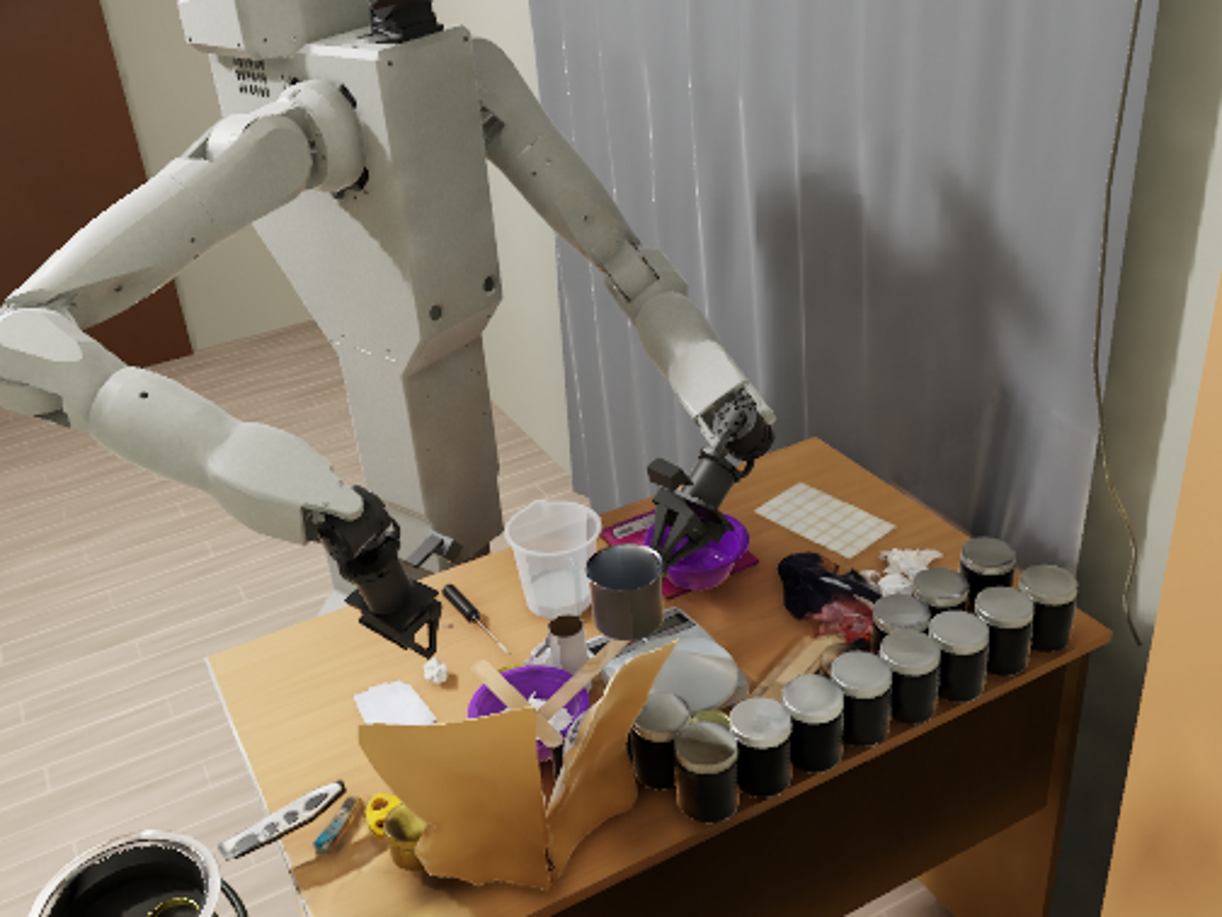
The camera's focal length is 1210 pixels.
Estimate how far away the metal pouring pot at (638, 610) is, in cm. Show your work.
Actual span ~ 12.6 cm
Edges: (625, 543), (625, 639)
Span in the image = 639 - 543 = 96 px
Distance = focal length * actual span / span in the image = 1210 * 12.6 / 96 = 158.8 cm
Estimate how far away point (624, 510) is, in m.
2.052
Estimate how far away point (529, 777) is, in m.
1.315
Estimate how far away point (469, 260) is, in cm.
184.1
